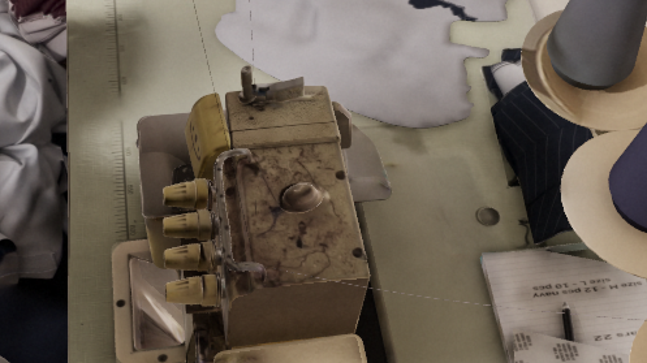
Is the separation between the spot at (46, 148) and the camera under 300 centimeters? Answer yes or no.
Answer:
yes
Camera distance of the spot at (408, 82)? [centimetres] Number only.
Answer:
109.1
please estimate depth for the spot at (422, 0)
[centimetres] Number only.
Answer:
117.6
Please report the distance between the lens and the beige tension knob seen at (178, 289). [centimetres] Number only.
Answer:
71.2
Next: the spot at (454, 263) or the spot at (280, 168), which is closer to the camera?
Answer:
spot at (280, 168)
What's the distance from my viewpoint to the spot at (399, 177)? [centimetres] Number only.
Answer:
101.8
